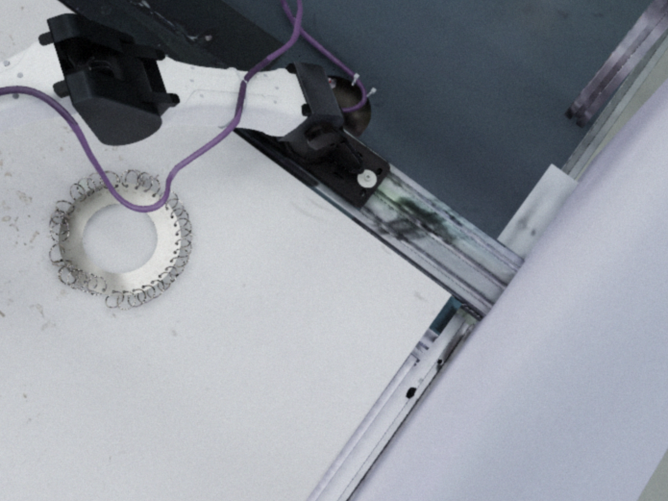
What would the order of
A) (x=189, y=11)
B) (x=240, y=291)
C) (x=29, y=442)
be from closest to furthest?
(x=29, y=442) → (x=240, y=291) → (x=189, y=11)

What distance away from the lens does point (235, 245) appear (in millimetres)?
1328

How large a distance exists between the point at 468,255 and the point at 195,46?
1.411ft

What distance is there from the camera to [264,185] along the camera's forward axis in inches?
53.52

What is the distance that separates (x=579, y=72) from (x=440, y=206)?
282mm

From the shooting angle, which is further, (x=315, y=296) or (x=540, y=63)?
(x=540, y=63)

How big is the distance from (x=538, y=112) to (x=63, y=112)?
69.3 centimetres

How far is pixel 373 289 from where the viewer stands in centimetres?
133.8

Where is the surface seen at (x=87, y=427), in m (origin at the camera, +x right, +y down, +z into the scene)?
(-0.269, 0.193, 1.230)

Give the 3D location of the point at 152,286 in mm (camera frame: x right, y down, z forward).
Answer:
(-209, 41, 1291)

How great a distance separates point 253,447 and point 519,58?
621 mm

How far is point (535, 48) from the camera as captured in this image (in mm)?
1485

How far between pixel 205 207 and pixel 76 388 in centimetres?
26.0

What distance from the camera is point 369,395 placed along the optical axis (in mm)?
1295

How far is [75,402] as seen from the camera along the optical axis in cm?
123.7

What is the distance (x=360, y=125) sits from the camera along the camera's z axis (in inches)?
58.27

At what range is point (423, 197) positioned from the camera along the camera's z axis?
1.397 metres

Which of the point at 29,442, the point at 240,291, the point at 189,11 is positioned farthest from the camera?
the point at 189,11

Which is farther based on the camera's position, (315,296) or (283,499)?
(315,296)

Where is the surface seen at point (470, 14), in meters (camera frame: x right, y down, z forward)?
(0.182, -0.314, 1.486)

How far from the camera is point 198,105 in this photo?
1.121 meters

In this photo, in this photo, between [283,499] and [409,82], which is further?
[409,82]

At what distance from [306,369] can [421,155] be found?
1.029ft
